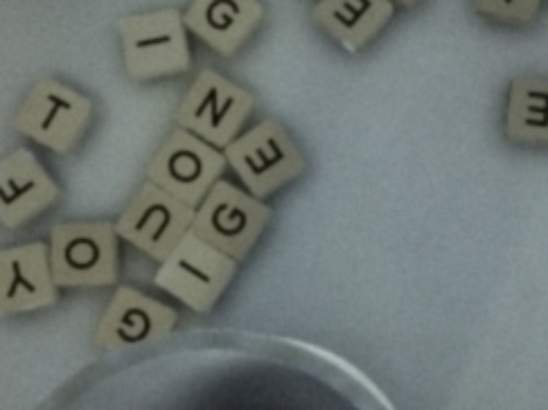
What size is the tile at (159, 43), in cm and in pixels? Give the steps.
Actual size ≈ 2.0 cm
Endpoints: (124, 50), (186, 38)
Size in the image = sqrt((186 - 124)^2 + (50 - 38)^2) = 63 px
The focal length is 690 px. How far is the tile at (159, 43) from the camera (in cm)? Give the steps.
Distance = focal length * actual size / size in the image = 690 * 2.0 / 63 = 21.9 cm
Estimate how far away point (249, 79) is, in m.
0.224
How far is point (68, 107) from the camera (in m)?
0.218
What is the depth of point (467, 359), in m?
0.218
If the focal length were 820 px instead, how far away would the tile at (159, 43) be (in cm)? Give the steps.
Distance = focal length * actual size / size in the image = 820 * 2.0 / 63 = 26.0 cm
